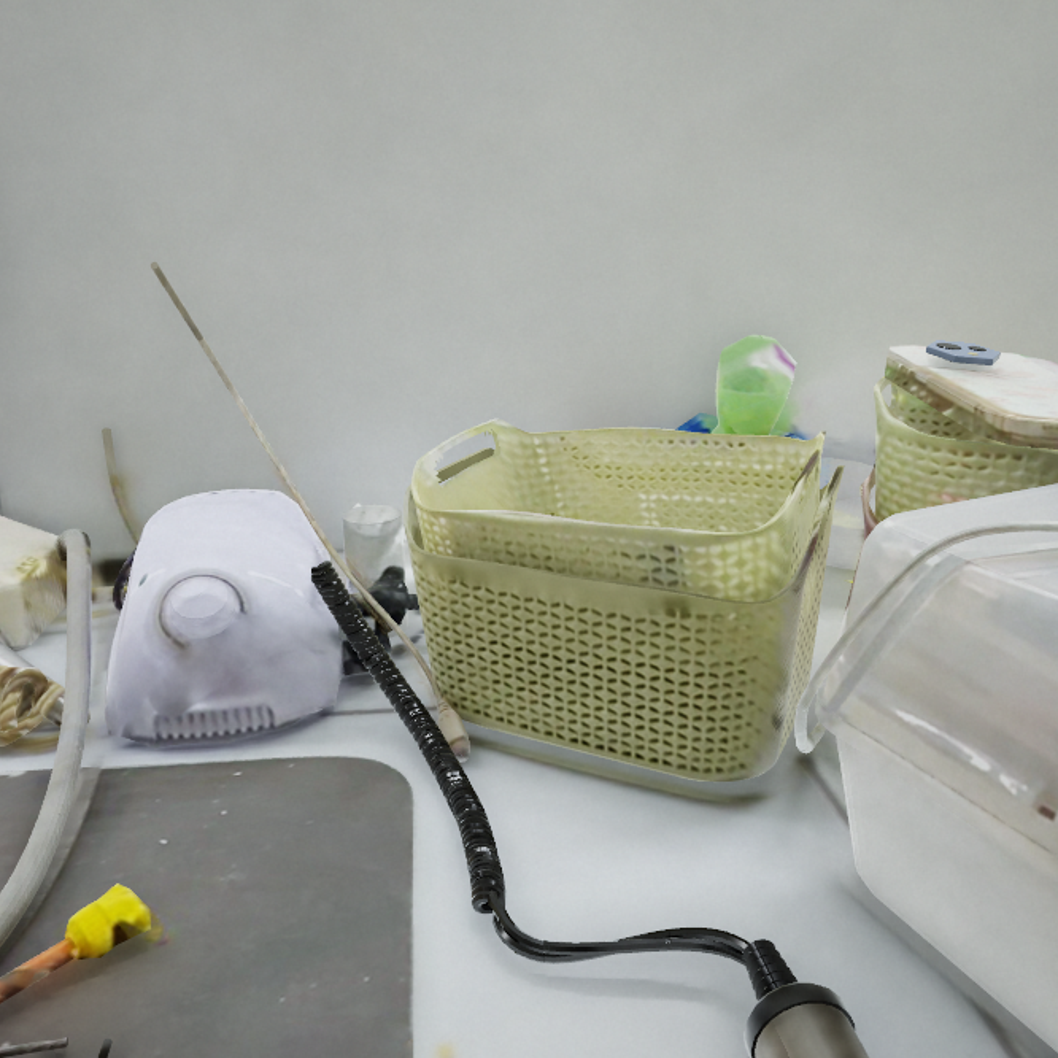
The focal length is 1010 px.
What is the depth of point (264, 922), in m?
0.313
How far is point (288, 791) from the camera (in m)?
0.380
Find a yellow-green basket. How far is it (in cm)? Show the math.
Pixel: (593, 679)
Opposite edges: (426, 639), (818, 622)
Size in pixels = sqrt((818 - 426)^2 + (639 - 622)^2) = 392 px
True size: about 15.6 cm
Distance = focal length * true size / size in pixels = 1010 * 15.6 / 392 = 40.2 cm
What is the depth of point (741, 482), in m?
0.451
